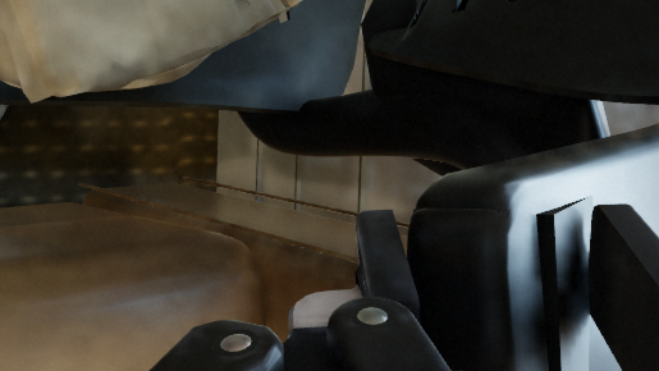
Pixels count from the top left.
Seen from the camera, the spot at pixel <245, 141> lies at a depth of 0.795 metres.
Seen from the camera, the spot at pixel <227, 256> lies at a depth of 0.569 metres.
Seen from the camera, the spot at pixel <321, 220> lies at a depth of 0.660 metres.
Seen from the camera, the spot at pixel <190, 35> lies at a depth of 0.349 metres.
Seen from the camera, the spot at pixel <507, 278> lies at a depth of 0.147 metres.
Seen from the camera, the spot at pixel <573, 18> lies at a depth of 0.327 metres.
